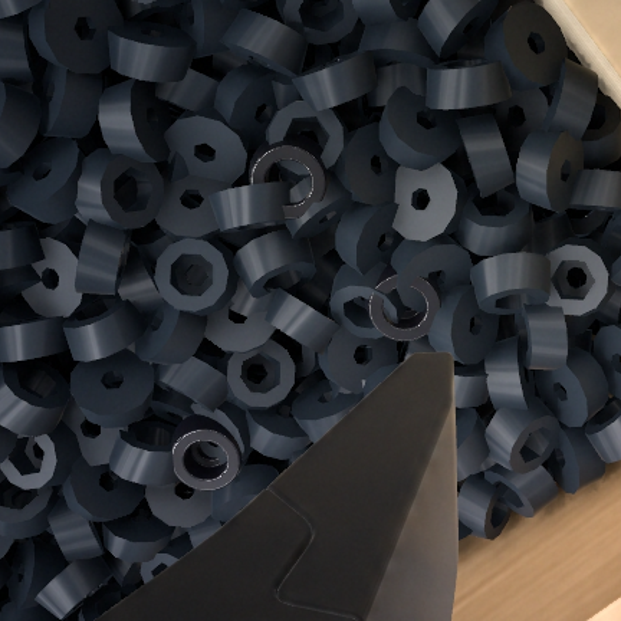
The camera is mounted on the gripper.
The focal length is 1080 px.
Q: sideways move needed to align with the small black cylinder near (x=263, y=154)?
A: Left 45mm
Q: how about the spot at pixel (x=565, y=607), up or down from the gripper's centerline in the gripper cam?
A: Down
Q: left or right to line up w/ the spot at pixel (x=25, y=127)?
A: Left
Q: Tell me which way, left or right, the TCP should go for the spot at pixel (x=171, y=240).
A: Left
Q: From the camera, how far is the spot at pixel (x=565, y=607)?
A: 198mm
Q: From the jaws, how far left or right is the spot at pixel (x=565, y=607)?
A: Right 9mm
Q: Work out how far the small black cylinder near (x=263, y=154) is from the camera's viewpoint.
A: 196mm
Q: How much more must the gripper move forward for its fingers to be level with the spot at pixel (x=171, y=240)?
A: 97mm
